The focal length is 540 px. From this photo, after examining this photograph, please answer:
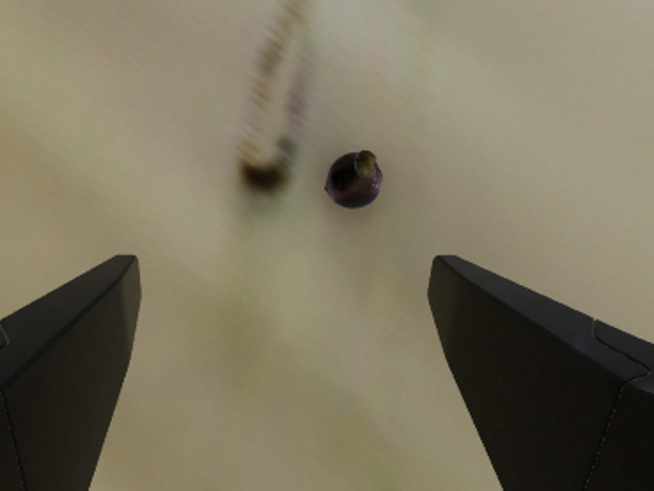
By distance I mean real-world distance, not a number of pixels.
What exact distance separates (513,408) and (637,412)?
0.024 m

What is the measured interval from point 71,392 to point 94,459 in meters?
0.017

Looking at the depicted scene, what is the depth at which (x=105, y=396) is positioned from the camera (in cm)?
8.7

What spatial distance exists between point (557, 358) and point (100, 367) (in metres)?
0.067

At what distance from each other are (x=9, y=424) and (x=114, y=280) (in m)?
0.034

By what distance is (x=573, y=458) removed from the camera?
0.248 feet

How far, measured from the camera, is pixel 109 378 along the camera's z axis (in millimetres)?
88

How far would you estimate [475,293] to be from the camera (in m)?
0.096

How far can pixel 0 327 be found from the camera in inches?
2.77

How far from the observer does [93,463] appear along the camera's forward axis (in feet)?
0.275

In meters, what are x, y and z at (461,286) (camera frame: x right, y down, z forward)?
(0.023, 0.007, 0.100)

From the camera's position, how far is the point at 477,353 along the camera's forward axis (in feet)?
0.317

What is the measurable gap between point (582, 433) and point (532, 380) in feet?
0.034

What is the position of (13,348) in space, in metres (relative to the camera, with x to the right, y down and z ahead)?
(-0.039, 0.013, 0.065)

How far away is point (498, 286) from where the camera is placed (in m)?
0.096

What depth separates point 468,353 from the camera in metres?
0.099

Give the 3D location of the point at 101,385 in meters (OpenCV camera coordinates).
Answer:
(-0.037, 0.023, 0.085)

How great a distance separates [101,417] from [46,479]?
18 mm
